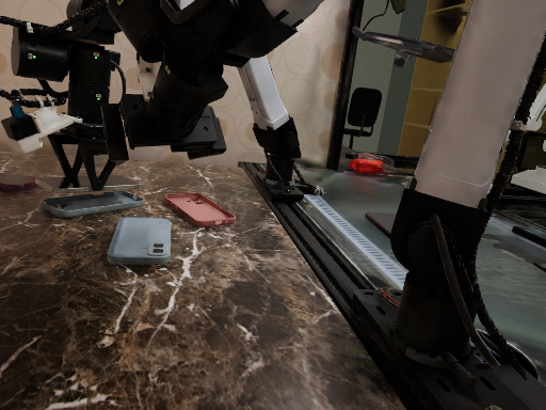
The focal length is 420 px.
Find the depth of the pink phone case at (x=183, y=205). Report lengths in centimeters. No need to be exact. 75 cm
Find the depth of the surface at (x=127, y=184). Report lengths in centimeters. No need to be exact. 70 cm
Find the depth of the red pouch at (x=366, y=168). Report lengths in centimeters. No need to be exact. 126 cm
Find the depth of the light blue phone case at (x=78, y=206). Report lengths in centimeters. No need to be exact. 68 cm
